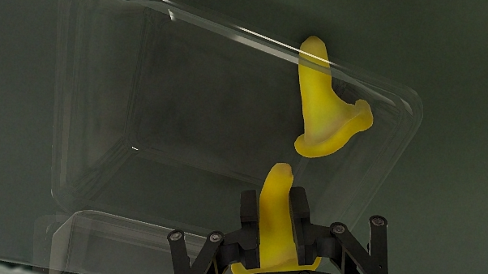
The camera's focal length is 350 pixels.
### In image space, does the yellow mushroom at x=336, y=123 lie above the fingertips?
Yes

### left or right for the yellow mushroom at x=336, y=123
Right

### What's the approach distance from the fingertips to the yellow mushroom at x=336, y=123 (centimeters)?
2.2cm

